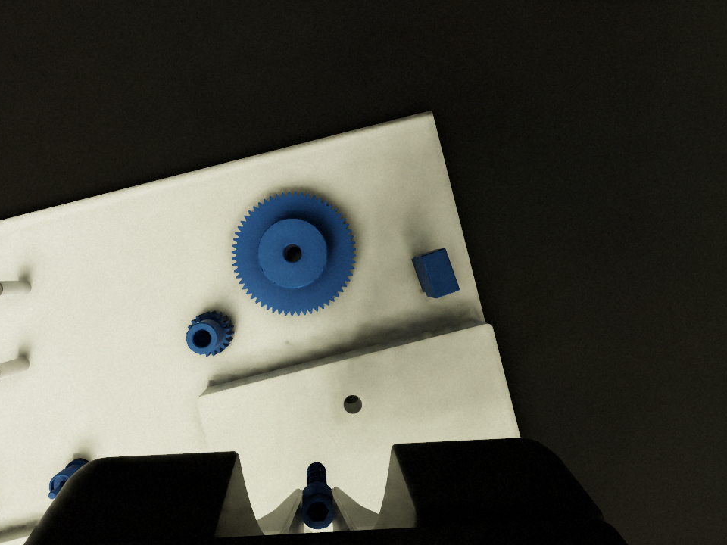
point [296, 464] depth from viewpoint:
18.2 centimeters
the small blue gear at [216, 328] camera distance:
17.3 centimeters
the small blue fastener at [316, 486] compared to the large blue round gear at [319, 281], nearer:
the small blue fastener
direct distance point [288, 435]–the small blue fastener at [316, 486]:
5.2 centimeters
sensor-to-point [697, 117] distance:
22.9 centimeters
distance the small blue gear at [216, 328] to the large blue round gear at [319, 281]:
5.4 centimeters
